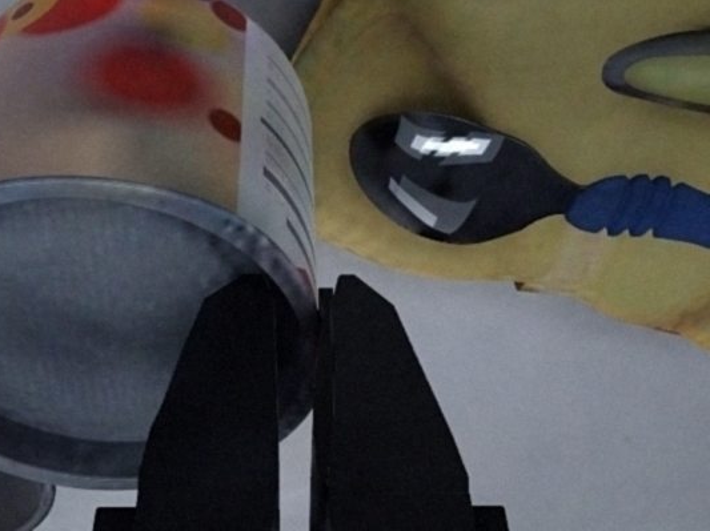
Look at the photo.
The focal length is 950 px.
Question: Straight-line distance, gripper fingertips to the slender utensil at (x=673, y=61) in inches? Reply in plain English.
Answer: That's about 3.9 inches.

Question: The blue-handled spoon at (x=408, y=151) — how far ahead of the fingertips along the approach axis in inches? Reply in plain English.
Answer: 2.6 inches ahead.

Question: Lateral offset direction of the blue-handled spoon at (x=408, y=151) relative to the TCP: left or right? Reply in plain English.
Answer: Right for the blue-handled spoon at (x=408, y=151).

